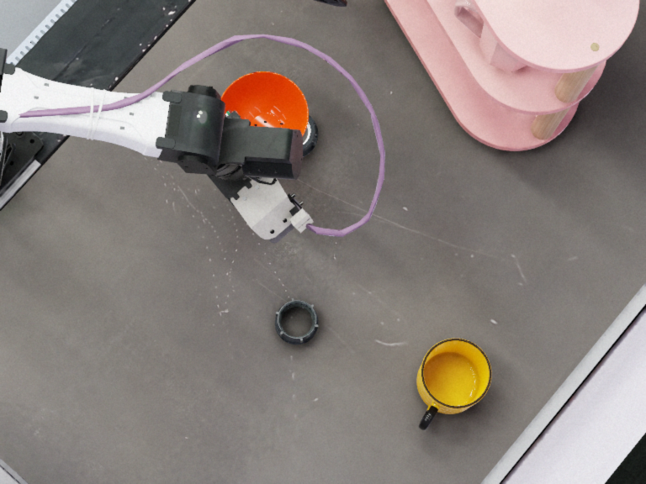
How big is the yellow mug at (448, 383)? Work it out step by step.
Real size ~ 9.2 cm
Edge pixels: (430, 347), (462, 411)
Apparent size = sqrt((462 - 430)**2 + (411 - 347)**2) = 72 px
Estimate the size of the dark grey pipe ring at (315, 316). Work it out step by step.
Real size ~ 5.8 cm
Edge pixels: (296, 300), (296, 344)
Apparent size = 344 - 300 = 44 px
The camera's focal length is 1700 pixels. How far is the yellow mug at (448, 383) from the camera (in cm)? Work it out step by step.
Depth = focal length * real size / apparent size = 1700 * 9.2 / 72 = 217.2 cm
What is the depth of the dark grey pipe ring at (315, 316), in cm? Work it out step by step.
Depth = focal length * real size / apparent size = 1700 * 5.8 / 44 = 224.1 cm
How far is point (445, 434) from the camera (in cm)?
219.9
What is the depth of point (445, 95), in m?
2.272
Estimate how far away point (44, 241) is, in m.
2.231
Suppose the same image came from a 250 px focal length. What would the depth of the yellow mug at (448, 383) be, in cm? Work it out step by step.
Depth = focal length * real size / apparent size = 250 * 9.2 / 72 = 31.9 cm
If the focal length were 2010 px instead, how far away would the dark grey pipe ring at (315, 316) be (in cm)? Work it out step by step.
Depth = focal length * real size / apparent size = 2010 * 5.8 / 44 = 265.0 cm
